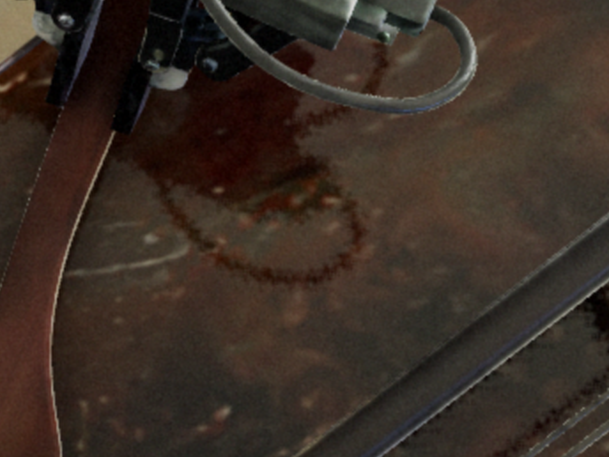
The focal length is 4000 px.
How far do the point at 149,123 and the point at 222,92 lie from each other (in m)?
0.03

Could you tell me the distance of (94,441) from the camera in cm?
139.2

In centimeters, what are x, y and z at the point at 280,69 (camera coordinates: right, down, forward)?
(-0.7, -4.6, 116.4)

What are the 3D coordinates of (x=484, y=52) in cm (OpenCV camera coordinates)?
(6.4, -6.2, 141.7)

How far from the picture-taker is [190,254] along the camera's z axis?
1402 mm

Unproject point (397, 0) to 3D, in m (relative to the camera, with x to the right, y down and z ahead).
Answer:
(0.028, -0.068, 1.189)

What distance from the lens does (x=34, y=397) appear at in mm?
1358

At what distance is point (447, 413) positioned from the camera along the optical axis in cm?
140.1

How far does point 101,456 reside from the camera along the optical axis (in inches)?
54.80

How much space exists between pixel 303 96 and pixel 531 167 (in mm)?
84

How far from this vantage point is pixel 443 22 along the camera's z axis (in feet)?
3.91

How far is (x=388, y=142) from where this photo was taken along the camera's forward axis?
1.41 meters

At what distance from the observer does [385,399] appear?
1.08 m

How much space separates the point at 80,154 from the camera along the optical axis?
53.86 inches
